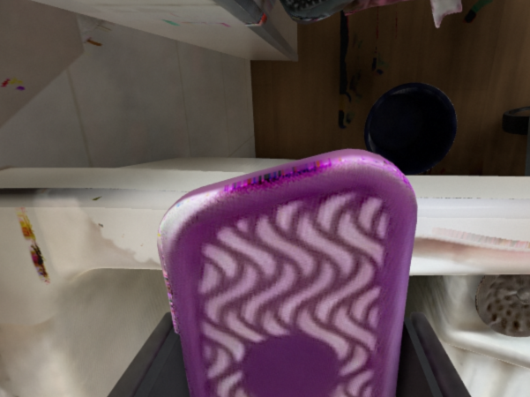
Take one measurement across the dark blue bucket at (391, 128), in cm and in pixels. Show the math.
True size ≈ 22.0 cm
Edge pixels: (375, 102), (449, 149)
Apparent size = √((449 - 375)² + (149 - 102)²) = 88 px
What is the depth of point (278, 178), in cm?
6.9
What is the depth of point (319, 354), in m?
0.088
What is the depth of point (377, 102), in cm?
74.7
